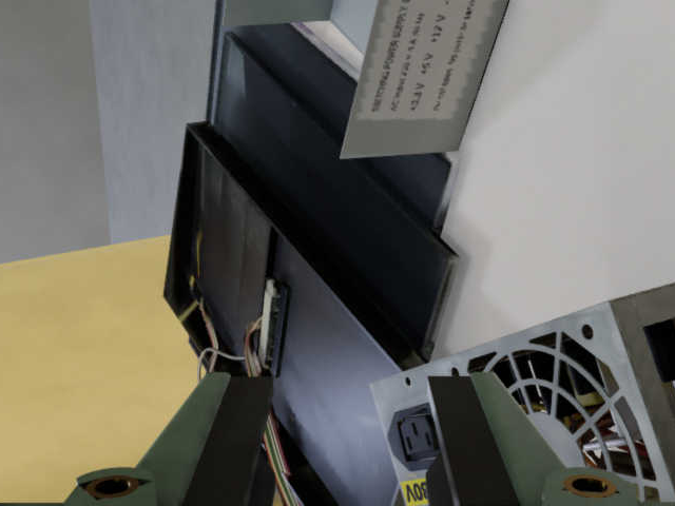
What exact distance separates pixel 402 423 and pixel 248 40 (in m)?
0.435

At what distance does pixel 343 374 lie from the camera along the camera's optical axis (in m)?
0.632

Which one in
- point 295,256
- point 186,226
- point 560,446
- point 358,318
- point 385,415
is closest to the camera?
point 560,446

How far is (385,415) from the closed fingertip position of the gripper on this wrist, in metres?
0.221

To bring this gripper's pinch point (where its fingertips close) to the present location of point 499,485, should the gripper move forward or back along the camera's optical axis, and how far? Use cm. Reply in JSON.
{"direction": "back", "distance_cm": 4.4}

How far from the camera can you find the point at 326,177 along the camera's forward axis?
2.126 feet

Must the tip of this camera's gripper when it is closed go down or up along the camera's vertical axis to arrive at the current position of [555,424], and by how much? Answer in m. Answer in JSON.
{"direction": "down", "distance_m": 0.022}

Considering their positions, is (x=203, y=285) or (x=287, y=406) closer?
(x=287, y=406)

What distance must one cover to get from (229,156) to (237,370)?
0.589 feet

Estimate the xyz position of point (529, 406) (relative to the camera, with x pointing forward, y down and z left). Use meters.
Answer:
(0.303, 0.050, -0.063)

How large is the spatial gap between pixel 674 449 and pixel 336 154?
15.78 inches

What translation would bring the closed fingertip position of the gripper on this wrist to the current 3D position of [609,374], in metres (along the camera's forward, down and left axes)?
(0.186, 0.014, -0.100)

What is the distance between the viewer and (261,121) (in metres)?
0.716

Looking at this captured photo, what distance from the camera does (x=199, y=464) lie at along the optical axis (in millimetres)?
128

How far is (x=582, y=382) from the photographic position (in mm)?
331

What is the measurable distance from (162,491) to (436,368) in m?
0.236

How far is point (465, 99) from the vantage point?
1.666ft

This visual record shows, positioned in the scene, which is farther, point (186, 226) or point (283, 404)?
point (186, 226)

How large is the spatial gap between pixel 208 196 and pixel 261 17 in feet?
0.686

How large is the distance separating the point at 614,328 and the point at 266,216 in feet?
1.383

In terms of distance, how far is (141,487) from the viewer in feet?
0.353

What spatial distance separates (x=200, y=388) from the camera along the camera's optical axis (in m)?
0.155

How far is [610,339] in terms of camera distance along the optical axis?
267 millimetres

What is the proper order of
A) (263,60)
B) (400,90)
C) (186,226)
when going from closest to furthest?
(400,90), (263,60), (186,226)

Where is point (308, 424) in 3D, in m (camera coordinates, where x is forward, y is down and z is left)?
(0.692, 0.127, 0.022)

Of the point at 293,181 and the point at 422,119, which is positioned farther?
the point at 293,181

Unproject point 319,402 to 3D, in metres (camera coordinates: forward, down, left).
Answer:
(0.670, 0.107, 0.013)
